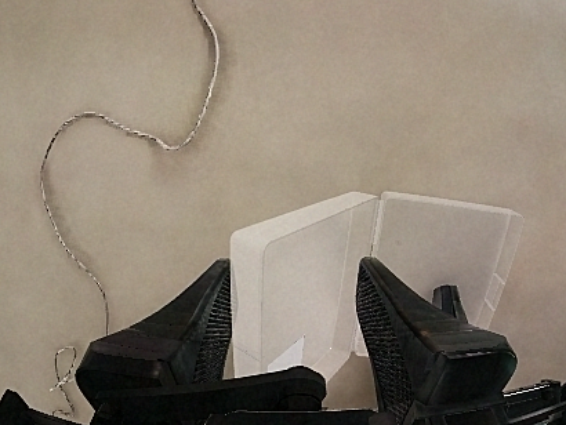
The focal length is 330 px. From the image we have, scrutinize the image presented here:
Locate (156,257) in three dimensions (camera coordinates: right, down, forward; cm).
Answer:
(-8.8, 3.0, 21.4)

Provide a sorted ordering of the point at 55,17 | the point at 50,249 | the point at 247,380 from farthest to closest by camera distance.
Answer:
the point at 50,249 → the point at 55,17 → the point at 247,380

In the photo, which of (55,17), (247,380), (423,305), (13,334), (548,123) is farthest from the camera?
(13,334)

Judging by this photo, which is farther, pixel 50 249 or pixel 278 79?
pixel 50 249

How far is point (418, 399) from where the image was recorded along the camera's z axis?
0.196ft

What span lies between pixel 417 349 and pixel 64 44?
268 mm

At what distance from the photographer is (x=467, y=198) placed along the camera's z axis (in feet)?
0.563

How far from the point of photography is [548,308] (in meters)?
0.182

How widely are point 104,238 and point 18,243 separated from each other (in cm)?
11.9

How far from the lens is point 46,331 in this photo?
0.266 metres

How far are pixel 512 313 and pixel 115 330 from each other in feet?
1.048

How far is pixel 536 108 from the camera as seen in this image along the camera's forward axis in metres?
0.148

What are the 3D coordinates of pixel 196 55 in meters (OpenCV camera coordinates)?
(-0.051, -0.091, 0.171)

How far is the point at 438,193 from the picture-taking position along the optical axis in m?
0.174

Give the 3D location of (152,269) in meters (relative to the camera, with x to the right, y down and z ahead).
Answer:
(-0.093, 0.040, 0.217)

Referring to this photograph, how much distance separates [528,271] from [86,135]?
0.319m

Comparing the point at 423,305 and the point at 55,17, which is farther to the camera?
the point at 55,17

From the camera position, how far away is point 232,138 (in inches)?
7.20

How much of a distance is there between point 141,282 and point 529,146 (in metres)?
0.278

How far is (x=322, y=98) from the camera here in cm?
16.9

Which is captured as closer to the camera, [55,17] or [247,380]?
[247,380]

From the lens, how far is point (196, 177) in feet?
0.632

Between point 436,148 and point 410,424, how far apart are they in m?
0.148
